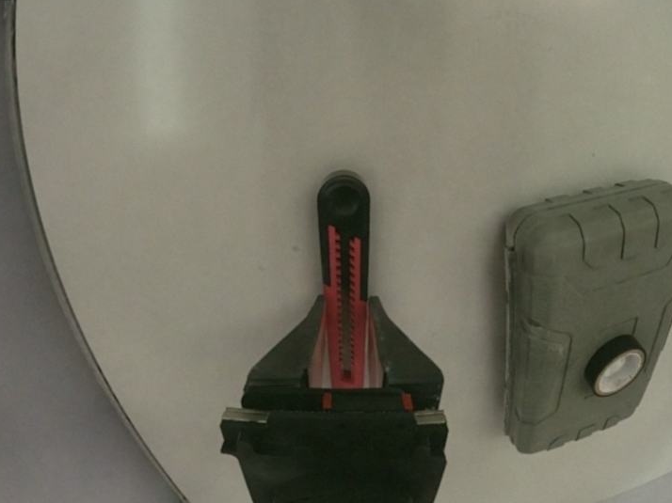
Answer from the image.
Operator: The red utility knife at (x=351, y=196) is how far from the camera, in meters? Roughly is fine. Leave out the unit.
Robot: 0.16
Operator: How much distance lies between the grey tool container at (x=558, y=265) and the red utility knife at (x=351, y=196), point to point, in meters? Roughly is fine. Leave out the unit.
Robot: 0.10
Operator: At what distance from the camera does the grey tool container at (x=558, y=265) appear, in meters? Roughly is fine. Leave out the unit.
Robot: 0.14
